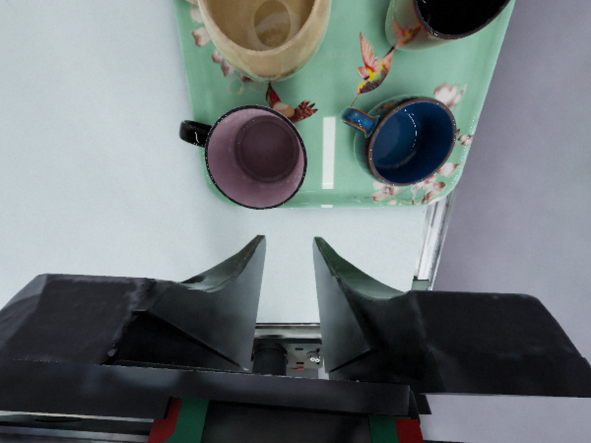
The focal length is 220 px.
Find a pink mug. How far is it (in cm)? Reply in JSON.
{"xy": [246, 174], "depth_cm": 27.4}
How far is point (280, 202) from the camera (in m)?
0.208
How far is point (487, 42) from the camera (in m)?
0.212
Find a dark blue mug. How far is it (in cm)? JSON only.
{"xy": [426, 127], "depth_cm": 24.0}
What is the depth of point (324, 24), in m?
0.167
